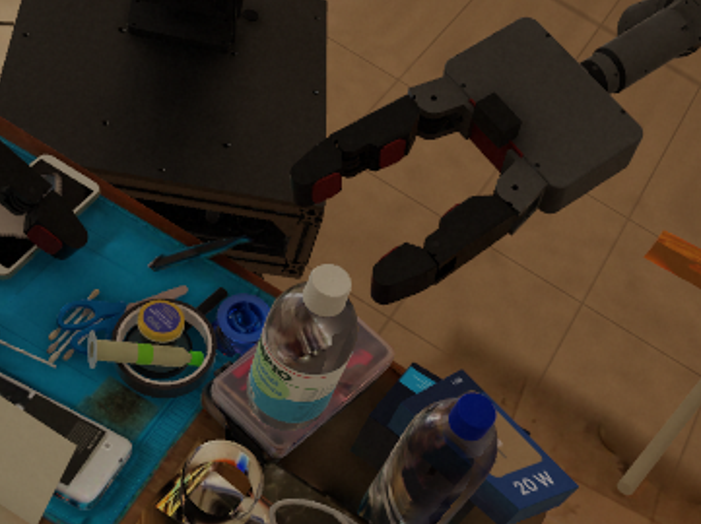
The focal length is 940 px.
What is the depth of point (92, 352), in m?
0.818
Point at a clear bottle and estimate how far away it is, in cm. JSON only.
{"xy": [300, 346], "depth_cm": 70.1}
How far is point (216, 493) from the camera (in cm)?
74.8
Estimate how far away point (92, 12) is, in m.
1.561
